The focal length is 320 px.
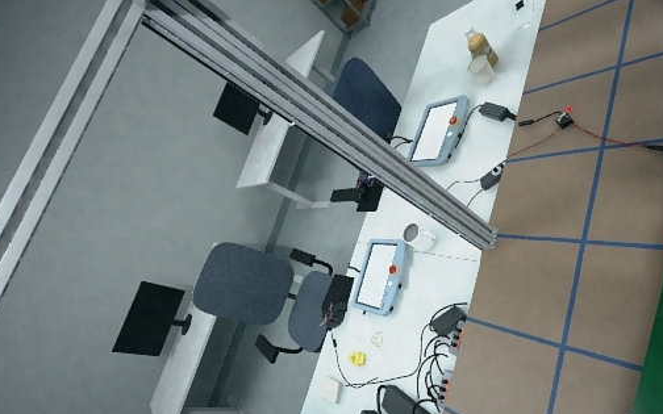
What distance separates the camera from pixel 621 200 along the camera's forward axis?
2.114 ft

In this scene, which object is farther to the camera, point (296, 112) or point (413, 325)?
point (413, 325)

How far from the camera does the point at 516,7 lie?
4.137 ft

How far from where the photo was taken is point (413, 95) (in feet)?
5.184

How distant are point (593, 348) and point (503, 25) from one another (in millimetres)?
1250

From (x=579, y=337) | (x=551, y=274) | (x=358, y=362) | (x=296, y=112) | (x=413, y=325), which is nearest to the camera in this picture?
(x=296, y=112)

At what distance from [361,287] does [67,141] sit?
3.530ft

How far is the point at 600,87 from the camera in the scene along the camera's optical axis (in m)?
0.792

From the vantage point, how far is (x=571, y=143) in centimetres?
78.8

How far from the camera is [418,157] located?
132.6 cm

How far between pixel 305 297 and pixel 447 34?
169.4 centimetres

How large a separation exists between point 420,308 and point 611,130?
0.722 m

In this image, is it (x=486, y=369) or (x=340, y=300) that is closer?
(x=486, y=369)

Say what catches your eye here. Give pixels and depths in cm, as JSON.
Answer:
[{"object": "pendant", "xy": [378, 279], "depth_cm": 121.6}, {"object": "power brick", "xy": [399, 400], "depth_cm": 90.7}, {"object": "drink bottle", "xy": [478, 40], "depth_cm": 116.3}]

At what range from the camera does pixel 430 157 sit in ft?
4.154

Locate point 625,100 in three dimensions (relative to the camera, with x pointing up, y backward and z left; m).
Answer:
(0.255, -0.729, -0.728)

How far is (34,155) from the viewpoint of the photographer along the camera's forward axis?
360 millimetres

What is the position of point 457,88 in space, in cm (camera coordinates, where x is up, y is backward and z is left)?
(48.8, -135.0, -55.6)
